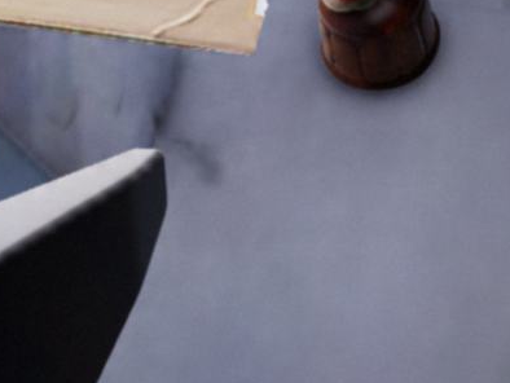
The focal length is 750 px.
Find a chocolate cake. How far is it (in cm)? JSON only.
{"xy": [381, 17], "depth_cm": 34.6}
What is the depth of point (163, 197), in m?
0.114
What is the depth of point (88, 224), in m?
0.089
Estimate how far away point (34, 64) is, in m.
0.283
